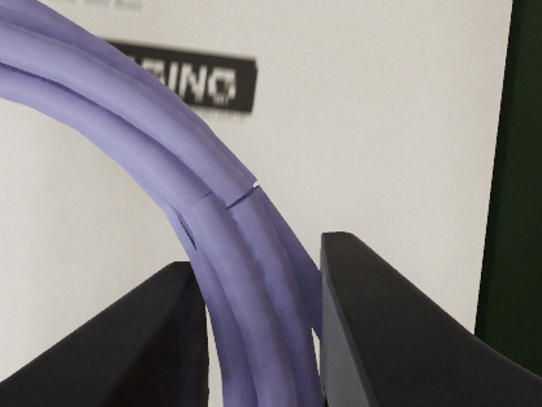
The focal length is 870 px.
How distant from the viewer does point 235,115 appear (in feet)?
0.396

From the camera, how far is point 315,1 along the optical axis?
0.395 ft

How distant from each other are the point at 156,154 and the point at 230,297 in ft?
0.040

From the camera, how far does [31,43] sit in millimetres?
65

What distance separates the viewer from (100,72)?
0.065m

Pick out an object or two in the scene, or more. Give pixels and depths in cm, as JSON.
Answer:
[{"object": "purple coiled cable", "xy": [272, 379], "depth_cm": 6.6}]

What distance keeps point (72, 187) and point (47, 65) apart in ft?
0.192

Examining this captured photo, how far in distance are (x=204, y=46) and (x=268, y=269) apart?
0.201 ft

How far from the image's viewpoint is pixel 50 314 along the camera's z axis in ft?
0.399

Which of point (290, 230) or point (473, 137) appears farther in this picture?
point (473, 137)

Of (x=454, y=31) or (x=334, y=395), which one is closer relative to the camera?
(x=334, y=395)

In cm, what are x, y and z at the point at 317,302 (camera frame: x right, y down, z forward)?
(0.4, 0.8, 7.0)

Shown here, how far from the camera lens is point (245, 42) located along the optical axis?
0.121 m

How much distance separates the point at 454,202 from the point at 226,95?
0.035 meters

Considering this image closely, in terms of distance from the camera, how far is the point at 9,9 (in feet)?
0.218

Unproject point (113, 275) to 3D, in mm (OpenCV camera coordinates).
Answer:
(-22, 10, 121)

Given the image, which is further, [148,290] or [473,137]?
[473,137]

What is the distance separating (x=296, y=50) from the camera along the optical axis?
12.0cm
